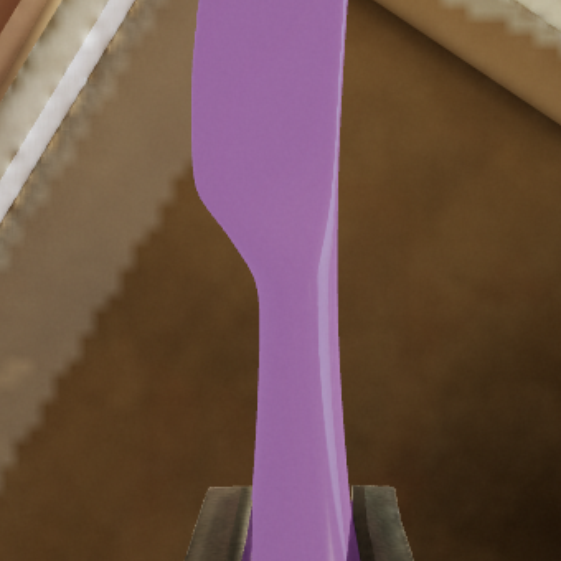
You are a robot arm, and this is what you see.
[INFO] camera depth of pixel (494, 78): 27 centimetres
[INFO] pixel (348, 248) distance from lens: 28 centimetres
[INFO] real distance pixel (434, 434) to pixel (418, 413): 1 centimetre
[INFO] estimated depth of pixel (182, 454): 29 centimetres
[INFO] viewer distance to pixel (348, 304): 29 centimetres
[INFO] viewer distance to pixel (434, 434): 30 centimetres
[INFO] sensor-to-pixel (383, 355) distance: 29 centimetres
